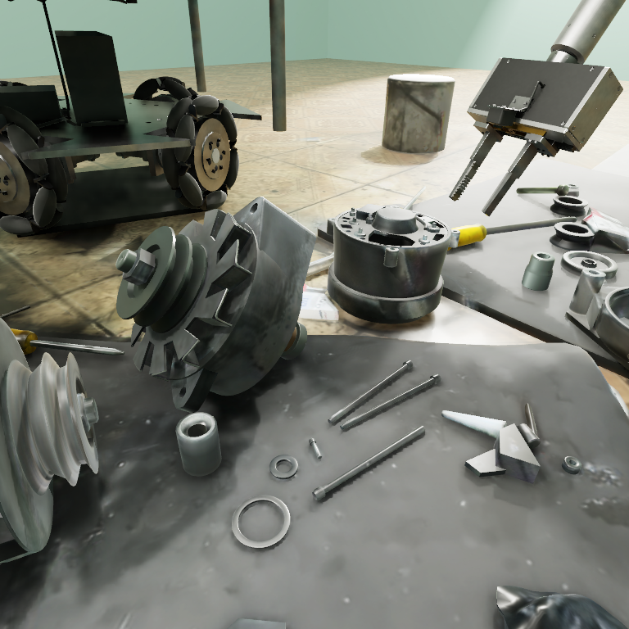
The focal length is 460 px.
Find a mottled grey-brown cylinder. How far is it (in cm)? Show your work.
Pixel: (409, 116)
Endpoints: (414, 152), (421, 74)
Span in the image = sqrt((421 - 414)**2 + (152 - 74)**2) = 78 px
True span ~ 18.7 cm
Depth = focal length * true span / span in the image = 460 * 18.7 / 78 = 110.3 cm
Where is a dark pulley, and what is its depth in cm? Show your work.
Pixel: (187, 260)
Endpoints: (139, 325), (186, 236)
Span in the image = sqrt((186 - 139)**2 + (325 - 236)**2) = 101 px
True span ~ 7.2 cm
Depth = focal length * true span / span in the image = 460 * 7.2 / 101 = 32.8 cm
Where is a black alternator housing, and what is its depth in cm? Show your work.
Pixel: (369, 265)
Endpoints: (368, 320), (399, 207)
Span in the image = sqrt((399 - 368)**2 + (320 - 207)**2) = 117 px
True span ~ 12.3 cm
Depth = focal length * true span / span in the image = 460 * 12.3 / 117 = 48.4 cm
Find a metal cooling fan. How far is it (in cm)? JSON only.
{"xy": [223, 277], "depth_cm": 31.6}
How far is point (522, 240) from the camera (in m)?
0.668
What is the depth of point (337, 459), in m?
0.332
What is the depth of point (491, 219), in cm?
74.0
